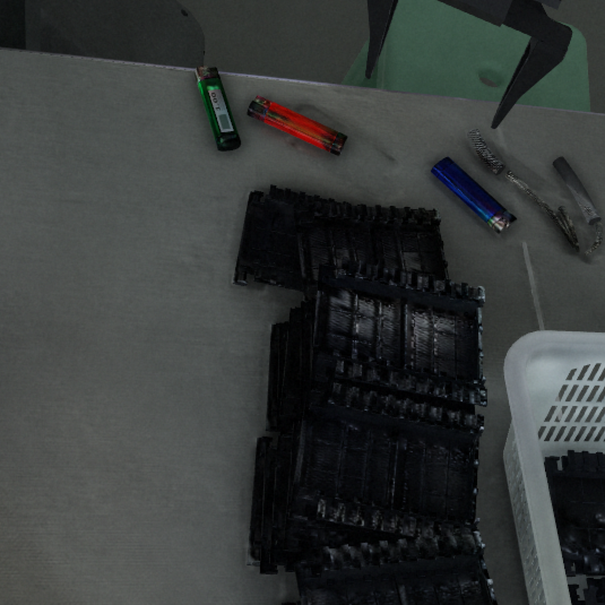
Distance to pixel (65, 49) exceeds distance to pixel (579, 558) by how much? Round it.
58 cm
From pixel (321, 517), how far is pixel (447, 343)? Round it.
17 cm
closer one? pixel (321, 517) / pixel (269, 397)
pixel (321, 517)
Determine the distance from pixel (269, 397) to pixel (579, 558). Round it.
25 cm
